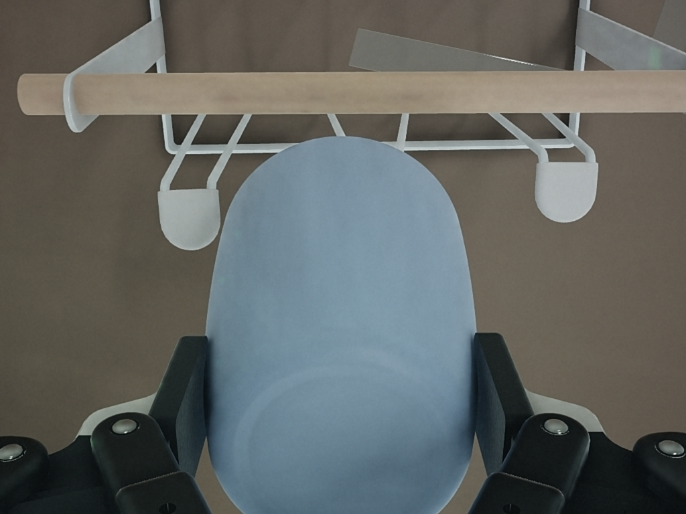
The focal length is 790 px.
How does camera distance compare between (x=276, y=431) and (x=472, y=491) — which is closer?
(x=276, y=431)

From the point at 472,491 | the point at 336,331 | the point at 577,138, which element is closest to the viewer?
the point at 336,331

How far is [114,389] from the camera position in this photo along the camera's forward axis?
0.529 m

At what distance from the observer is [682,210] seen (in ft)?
1.539

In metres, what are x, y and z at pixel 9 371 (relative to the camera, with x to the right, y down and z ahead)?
(-0.221, 0.076, 0.525)

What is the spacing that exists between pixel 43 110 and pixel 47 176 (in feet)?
0.676

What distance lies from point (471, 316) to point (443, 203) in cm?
5.0

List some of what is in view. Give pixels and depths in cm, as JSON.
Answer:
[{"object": "white cup holder", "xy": [130, 90], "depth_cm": 26.7}, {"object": "blue cup", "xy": [390, 391], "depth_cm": 15.5}]

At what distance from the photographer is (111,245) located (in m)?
0.480

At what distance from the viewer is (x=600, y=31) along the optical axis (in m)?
0.384

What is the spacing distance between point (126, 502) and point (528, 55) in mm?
378

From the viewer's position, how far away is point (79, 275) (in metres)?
0.489

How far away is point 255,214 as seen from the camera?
0.687ft

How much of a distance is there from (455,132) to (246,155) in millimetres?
121

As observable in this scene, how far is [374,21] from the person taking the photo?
1.416 ft

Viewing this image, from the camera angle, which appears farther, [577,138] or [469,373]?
[577,138]

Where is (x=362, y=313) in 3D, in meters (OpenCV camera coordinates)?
(0.004, 0.011, 0.158)

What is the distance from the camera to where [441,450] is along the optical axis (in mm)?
160
